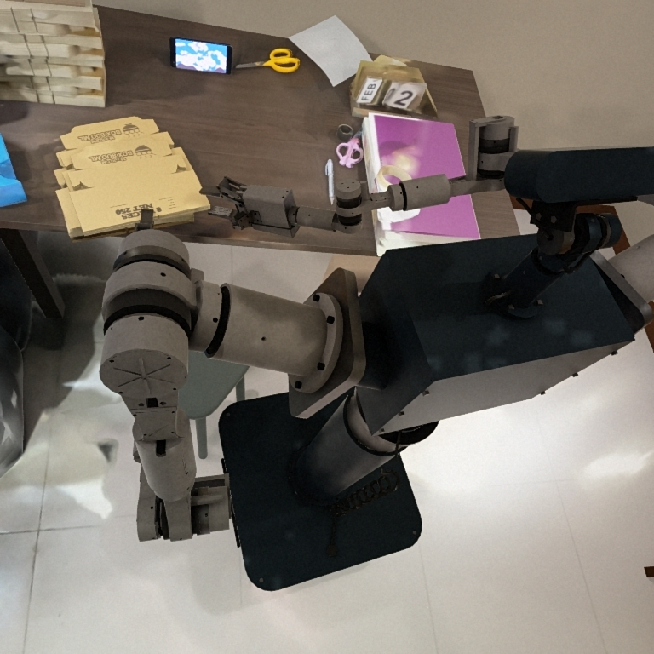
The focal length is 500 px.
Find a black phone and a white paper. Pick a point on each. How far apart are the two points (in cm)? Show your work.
Black phone: pixel (222, 55), depth: about 136.1 cm
White paper: pixel (345, 49), depth: about 146.9 cm
Difference across the image: about 34.6 cm
Depth difference = 146.9 - 136.1 = 10.8 cm
Total distance = sqrt(difference across the image^2 + depth difference^2) = sqrt(34.6^2 + 10.8^2) = 36.2 cm
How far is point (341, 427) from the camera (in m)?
0.989
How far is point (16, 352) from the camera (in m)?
1.561
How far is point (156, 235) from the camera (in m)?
0.513
